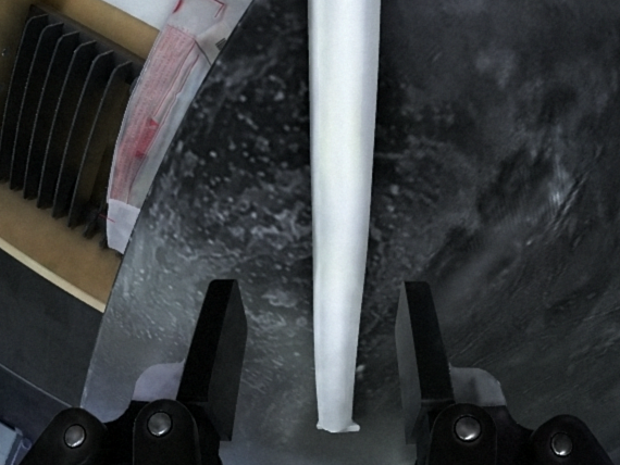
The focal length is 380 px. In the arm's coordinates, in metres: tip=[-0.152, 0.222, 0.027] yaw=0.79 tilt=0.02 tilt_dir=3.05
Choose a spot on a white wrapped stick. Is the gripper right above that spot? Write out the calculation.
White wrapped stick: pixel (356, 25)
Going straight down, the gripper lands at: (322, 266)
Offset right in the picture ≈ 0.009 m
Offset up in the picture ≈ 0.069 m
Picture right, in the arm's axes = (cos(yaw), sin(yaw)) = (cos(0.79), sin(0.79)) = (0.704, 0.710)
Picture up, in the arm's axes = (-sin(yaw), cos(yaw)) = (-0.710, 0.704)
Move = offset right × picture right + offset up × picture up = 0.009 × (0.704, 0.710) + 0.069 × (-0.710, 0.704) = (-0.043, 0.055) m
Target = tip + move = (-0.152, 0.222) + (-0.043, 0.055) = (-0.195, 0.277) m
Distance to move = √((-0.043)² + 0.055²) = 0.070 m
Lined up (within 0.02 m)? 0.070 ≥ 0.02, so no
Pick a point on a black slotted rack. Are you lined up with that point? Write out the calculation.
Black slotted rack: pixel (74, 96)
Going straight down, the gripper lands at: (322, 266)
Offset right in the picture ≈ -0.186 m
Offset up in the picture ≈ 0.034 m
Picture right, in the arm's axes = (cos(yaw), sin(yaw)) = (cos(0.79), sin(0.79)) = (0.704, 0.710)
Picture up, in the arm's axes = (-sin(yaw), cos(yaw)) = (-0.710, 0.704)
Move = offset right × picture right + offset up × picture up = -0.186 × (0.704, 0.710) + 0.034 × (-0.710, 0.704) = (-0.155, -0.108) m
Target = tip + move = (-0.152, 0.222) + (-0.155, -0.108) = (-0.307, 0.114) m
Distance to move = √((-0.155)² + (-0.108)²) = 0.189 m
Lined up (within 0.02 m)? 0.189 ≥ 0.02, so no
